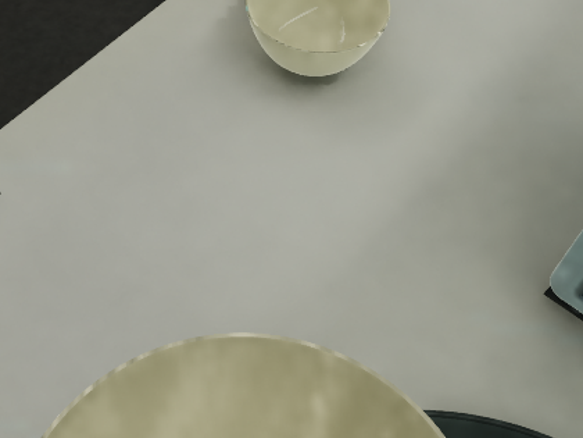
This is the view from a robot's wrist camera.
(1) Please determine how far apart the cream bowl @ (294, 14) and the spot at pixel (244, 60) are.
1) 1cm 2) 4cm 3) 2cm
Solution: 2
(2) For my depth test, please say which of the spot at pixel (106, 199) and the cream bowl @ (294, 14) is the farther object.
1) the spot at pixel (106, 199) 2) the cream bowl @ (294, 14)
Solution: 2
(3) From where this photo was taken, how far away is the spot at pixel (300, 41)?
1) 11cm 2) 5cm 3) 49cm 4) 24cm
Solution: 3
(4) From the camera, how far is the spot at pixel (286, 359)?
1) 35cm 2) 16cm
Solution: 2
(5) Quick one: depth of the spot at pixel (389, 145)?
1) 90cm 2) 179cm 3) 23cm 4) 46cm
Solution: 4
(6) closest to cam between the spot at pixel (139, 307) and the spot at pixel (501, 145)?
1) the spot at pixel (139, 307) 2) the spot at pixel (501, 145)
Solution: 1
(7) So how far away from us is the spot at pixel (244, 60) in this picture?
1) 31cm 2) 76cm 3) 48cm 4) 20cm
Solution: 3
